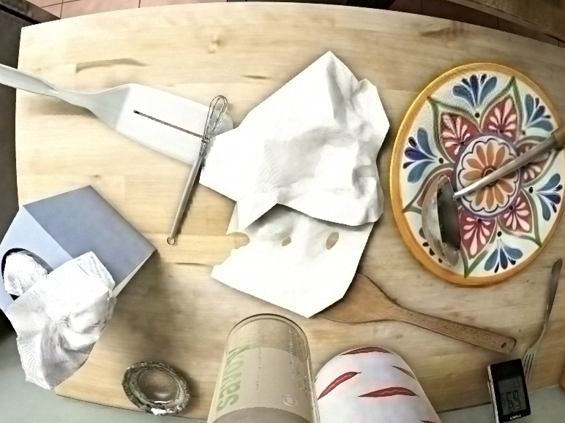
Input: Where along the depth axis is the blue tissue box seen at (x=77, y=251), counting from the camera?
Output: 281mm
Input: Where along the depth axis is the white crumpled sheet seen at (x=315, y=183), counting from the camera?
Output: 384mm
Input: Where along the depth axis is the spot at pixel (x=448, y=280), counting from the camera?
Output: 405mm
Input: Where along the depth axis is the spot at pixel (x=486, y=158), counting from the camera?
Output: 390mm
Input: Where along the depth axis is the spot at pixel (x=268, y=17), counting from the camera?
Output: 361mm
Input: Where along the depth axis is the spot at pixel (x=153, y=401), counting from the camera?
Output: 430mm
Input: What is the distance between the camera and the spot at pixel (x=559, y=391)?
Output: 464mm
